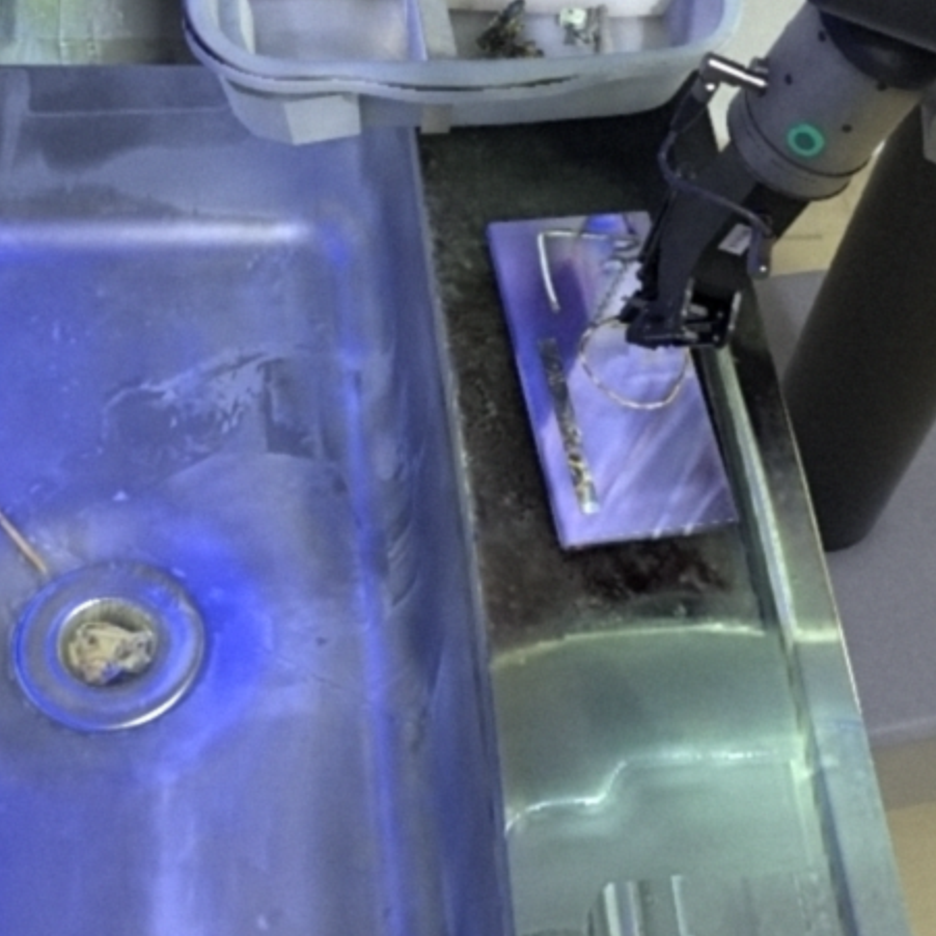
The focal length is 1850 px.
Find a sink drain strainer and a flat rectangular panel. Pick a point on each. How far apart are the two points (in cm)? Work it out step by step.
Sink drain strainer: at (94, 642), depth ≈ 90.7 cm
Flat rectangular panel: at (631, 463), depth ≈ 83.3 cm
Difference in the image plane ≈ 28.3 cm
Depth difference = 90.7 - 83.3 = 7.4 cm
Straight-line distance = sqrt(difference in the image plane^2 + depth difference^2) = sqrt(28.3^2 + 7.4^2) = 29.3 cm
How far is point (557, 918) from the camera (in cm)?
71.9
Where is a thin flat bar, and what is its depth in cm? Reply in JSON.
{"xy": [559, 395], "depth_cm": 84.3}
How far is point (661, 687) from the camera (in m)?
0.783
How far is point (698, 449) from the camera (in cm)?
84.5
